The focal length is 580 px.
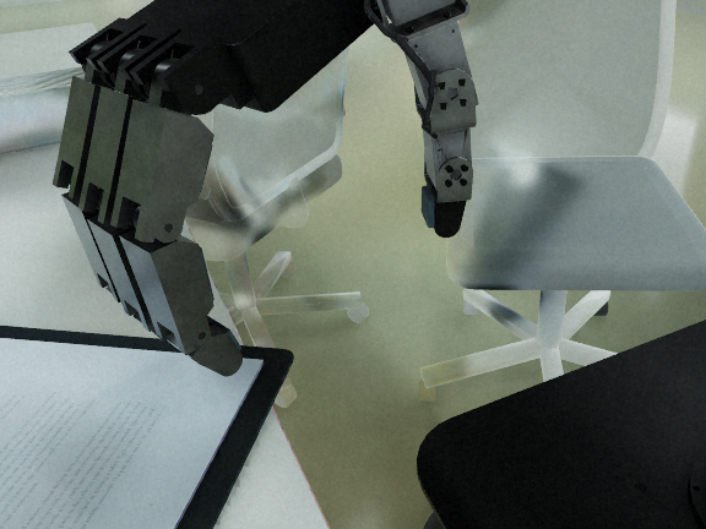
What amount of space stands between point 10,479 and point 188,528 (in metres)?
0.104

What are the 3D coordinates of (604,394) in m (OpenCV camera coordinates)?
(0.341, 0.177, 0.762)

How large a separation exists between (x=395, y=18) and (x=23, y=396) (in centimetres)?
30.3

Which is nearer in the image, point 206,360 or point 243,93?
point 243,93

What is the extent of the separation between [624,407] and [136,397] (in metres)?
0.632

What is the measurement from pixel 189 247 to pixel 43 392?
0.172 metres

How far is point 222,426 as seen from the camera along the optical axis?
12.73 inches

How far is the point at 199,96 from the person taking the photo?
243 millimetres

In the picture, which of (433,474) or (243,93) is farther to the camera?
(433,474)

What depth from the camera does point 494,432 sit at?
0.729 meters

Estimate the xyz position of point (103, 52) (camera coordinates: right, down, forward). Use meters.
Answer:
(-0.112, -0.096, 0.272)

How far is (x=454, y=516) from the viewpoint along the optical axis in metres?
0.639

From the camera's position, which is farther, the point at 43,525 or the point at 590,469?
the point at 590,469

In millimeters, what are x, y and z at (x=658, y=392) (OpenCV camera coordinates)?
(413, 173, 755)

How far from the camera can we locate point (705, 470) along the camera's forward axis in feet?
2.084

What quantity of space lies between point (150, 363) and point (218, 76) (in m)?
0.203

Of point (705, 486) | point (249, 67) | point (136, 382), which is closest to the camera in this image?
point (249, 67)

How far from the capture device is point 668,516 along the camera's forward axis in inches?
23.94

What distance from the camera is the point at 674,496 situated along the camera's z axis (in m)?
0.626

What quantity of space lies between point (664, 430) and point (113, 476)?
2.158 feet

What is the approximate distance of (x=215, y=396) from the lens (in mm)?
344

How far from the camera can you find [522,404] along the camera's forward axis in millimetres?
764

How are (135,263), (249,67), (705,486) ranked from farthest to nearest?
1. (705,486)
2. (135,263)
3. (249,67)
